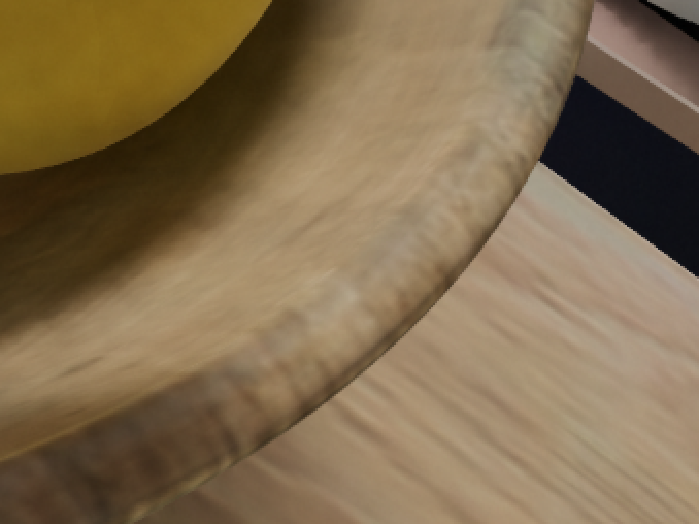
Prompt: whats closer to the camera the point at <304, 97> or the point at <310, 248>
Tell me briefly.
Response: the point at <310, 248>

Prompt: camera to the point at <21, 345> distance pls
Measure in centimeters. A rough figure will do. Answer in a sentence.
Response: The camera is 19 centimetres from the point at <21, 345>.

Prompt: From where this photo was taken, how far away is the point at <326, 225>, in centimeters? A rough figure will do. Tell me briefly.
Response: 18 centimetres.

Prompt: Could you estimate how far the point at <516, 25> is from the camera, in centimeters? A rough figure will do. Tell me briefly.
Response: 21 centimetres from the camera.

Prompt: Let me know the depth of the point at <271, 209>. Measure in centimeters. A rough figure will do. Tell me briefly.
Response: 20 centimetres from the camera.

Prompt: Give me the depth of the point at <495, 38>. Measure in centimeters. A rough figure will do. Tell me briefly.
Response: Roughly 21 centimetres from the viewpoint.

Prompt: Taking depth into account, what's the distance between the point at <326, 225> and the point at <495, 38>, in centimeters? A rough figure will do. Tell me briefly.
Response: Just about 3 centimetres.

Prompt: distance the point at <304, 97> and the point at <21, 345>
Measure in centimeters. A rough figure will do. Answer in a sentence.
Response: I get 5 centimetres.

